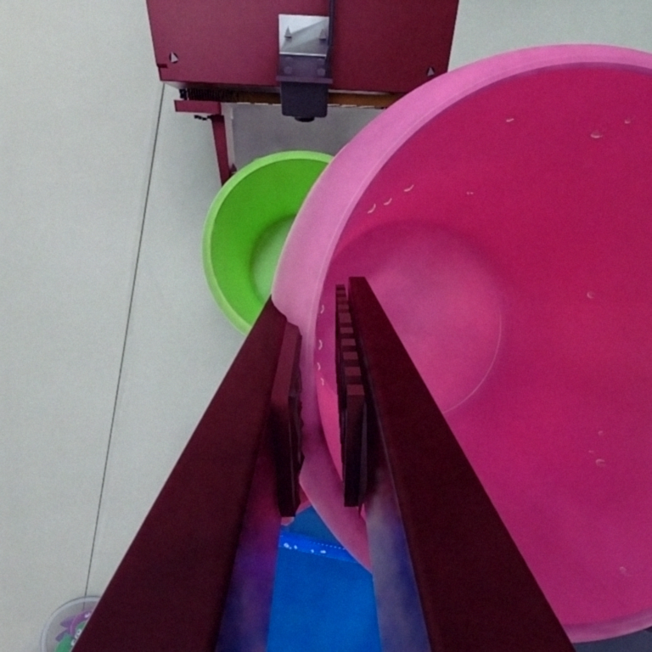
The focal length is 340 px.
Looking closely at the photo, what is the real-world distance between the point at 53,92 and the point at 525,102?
35.4cm

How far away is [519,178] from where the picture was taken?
3.94 inches

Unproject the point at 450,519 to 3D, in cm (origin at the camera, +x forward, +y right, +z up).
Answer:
(2.5, 0.9, -1.4)

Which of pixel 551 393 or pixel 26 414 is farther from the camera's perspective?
pixel 26 414

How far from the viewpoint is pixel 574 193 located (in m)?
0.097

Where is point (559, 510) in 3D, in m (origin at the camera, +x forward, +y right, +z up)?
(0.092, 0.064, -0.051)

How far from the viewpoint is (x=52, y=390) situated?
0.280m

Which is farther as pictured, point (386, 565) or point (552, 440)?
point (552, 440)

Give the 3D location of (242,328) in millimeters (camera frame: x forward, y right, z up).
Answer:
(190, -47, -1)

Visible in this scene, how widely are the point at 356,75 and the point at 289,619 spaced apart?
1.383 ft

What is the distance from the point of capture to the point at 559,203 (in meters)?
0.103

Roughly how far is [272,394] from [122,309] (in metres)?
0.291

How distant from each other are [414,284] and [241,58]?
15.6cm

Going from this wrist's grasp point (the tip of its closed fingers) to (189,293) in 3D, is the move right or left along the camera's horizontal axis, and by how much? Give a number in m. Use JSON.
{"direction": "left", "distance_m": 0.113}

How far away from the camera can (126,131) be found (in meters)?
0.271

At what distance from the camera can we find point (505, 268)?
14.7cm

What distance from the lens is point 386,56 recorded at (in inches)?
7.29

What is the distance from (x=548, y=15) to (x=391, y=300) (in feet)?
1.076

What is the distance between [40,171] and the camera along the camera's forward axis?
0.883ft

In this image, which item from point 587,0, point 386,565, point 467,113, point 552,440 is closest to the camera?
point 386,565

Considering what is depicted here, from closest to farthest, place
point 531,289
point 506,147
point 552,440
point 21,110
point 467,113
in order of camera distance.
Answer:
point 467,113 → point 506,147 → point 552,440 → point 531,289 → point 21,110

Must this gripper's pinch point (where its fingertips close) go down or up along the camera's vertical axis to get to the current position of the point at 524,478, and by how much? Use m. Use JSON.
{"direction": "down", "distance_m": 0.050}

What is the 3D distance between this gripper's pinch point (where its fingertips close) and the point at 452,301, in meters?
0.095

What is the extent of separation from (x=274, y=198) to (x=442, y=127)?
7.38 inches

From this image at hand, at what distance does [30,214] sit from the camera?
0.271 m

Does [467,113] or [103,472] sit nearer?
[467,113]

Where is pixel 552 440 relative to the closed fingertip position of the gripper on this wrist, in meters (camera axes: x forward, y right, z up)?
(0.033, 0.077, -0.040)
